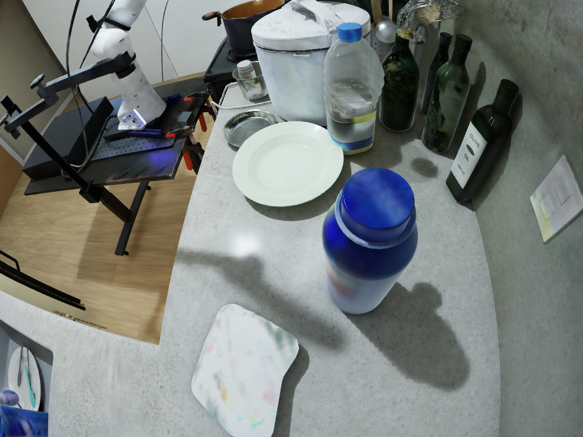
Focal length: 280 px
Measured from the camera, the blue bottle near x=366, y=201 is 0.21 m away.
In this image, the depth of the metal ladle near x=385, y=35 is roughly 0.50 m.
Judging by eye, the olive oil bottle near x=496, y=132 is 0.32 m from the camera.
